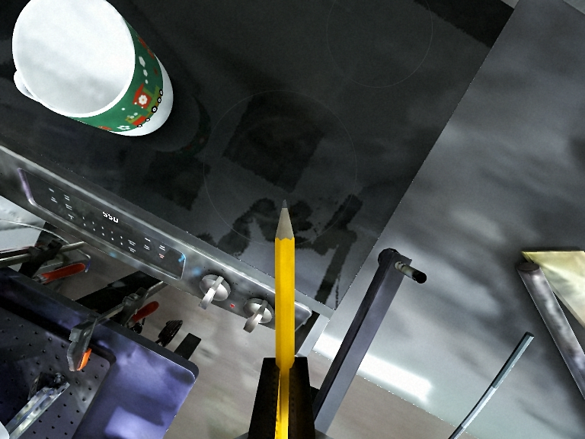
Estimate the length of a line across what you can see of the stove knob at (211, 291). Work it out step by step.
Physical size: about 4.7 cm
Endpoints: (201, 291), (229, 292)
Apparent size = sqrt((229 - 201)^2 + (292 - 291)^2) = 28 px
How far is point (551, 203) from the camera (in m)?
0.298
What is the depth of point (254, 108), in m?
0.279
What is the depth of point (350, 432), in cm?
135.8
